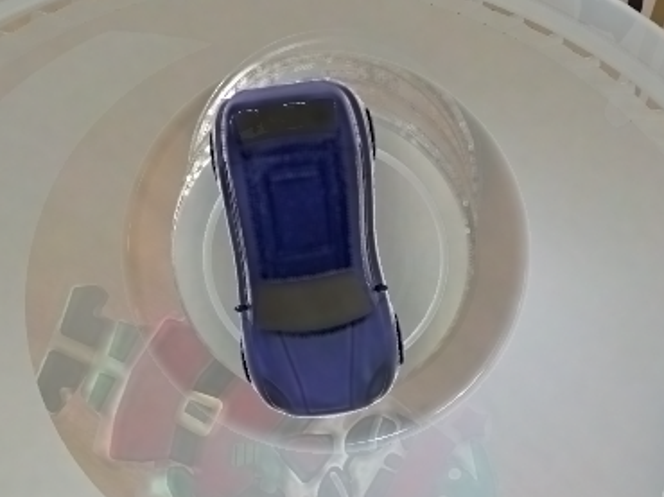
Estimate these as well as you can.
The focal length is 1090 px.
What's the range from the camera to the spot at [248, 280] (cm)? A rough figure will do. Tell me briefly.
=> Close to 21 cm.
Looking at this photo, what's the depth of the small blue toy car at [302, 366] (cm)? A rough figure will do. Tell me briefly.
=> 22 cm or so.
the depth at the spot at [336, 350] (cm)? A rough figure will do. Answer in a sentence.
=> It's about 22 cm away.
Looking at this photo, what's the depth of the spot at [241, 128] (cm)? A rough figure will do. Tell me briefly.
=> About 21 cm.
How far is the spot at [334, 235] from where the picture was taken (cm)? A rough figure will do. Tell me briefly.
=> 21 cm or so.
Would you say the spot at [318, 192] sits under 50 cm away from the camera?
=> yes
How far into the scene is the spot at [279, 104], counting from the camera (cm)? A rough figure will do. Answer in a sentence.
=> That's 21 cm.
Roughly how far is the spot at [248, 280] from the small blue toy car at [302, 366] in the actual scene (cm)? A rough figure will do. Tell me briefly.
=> About 2 cm.
